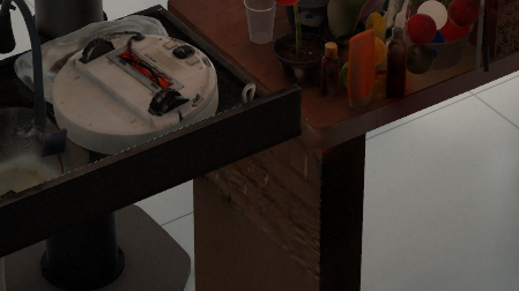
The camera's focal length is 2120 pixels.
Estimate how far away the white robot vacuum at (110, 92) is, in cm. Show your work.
Real span ≈ 35.6 cm
Edge pixels: (54, 115), (206, 55)
Span in pixels = √((206 - 54)² + (115 - 55)²) = 163 px
Depth = focal length · real span / span in pixels = 2120 · 35.6 / 163 = 463.0 cm
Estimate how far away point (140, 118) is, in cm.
440.9
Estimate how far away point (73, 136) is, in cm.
442.1
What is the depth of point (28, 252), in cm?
546.0
